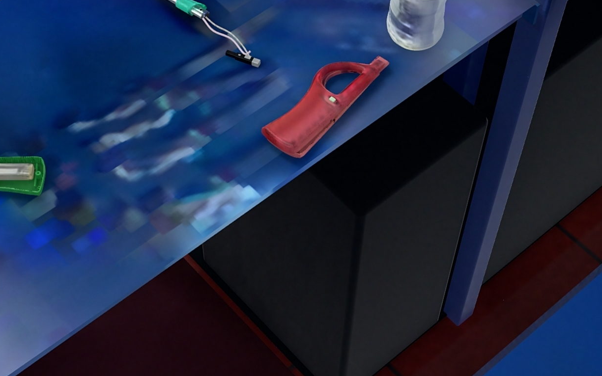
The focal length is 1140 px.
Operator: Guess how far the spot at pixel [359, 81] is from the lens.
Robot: I'd say 1.13 m.
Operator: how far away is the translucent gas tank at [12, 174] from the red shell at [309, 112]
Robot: About 0.29 m, straight-line.
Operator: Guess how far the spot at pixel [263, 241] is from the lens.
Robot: About 1.60 m.
